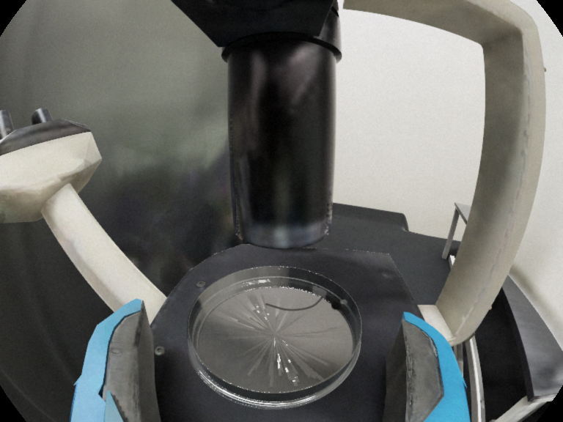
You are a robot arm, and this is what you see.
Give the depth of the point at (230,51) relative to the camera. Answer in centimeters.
It's about 7 cm away.
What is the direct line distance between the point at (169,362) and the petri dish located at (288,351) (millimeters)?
About 66 mm, straight-line.
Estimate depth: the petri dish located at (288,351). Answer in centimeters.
Its depth is about 11 cm.
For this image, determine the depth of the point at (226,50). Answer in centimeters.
Roughly 7 cm.
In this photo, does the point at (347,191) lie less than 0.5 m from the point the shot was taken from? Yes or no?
no
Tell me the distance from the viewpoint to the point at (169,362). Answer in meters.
Looks like 0.09 m.
